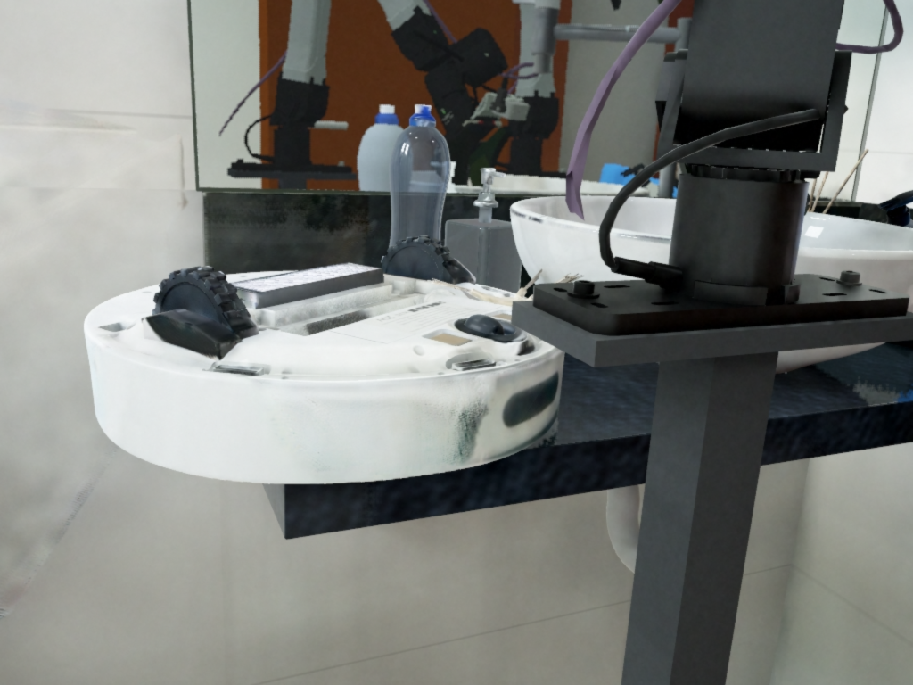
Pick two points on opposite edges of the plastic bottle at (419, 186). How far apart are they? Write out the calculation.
Actual size ≈ 6.0 cm
Edge pixels: (389, 186), (447, 186)
Apparent size = 447 − 389 = 58 px
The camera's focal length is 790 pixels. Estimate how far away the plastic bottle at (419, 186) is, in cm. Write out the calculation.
Distance from the camera = focal length × actual size / apparent size = 790 × 6.0 / 58 = 81.7 cm
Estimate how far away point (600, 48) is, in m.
0.948
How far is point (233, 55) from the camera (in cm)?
79.0
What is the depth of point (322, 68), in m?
0.827
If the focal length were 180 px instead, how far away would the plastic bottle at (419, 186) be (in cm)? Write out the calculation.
Distance from the camera = focal length × actual size / apparent size = 180 × 6.0 / 58 = 18.6 cm
